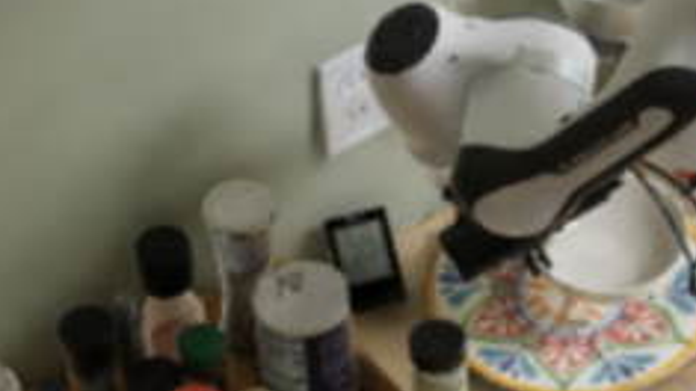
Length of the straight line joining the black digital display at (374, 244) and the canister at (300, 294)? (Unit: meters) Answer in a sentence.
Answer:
The canister at (300, 294) lies at a distance from the black digital display at (374, 244) of about 0.18 meters.
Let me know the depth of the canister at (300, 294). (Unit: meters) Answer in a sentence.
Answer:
The distance from the camera to the canister at (300, 294) is 2.92 meters.
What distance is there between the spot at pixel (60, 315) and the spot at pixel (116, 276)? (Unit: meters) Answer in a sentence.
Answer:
The spot at pixel (60, 315) and the spot at pixel (116, 276) sit about 0.06 meters from each other.
